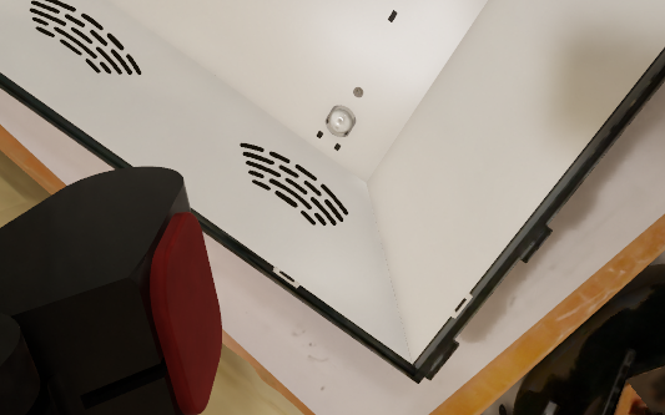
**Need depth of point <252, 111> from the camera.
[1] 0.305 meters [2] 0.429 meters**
2

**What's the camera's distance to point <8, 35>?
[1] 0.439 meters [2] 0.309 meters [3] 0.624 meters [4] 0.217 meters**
1

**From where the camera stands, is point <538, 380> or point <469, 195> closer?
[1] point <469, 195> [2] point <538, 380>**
1

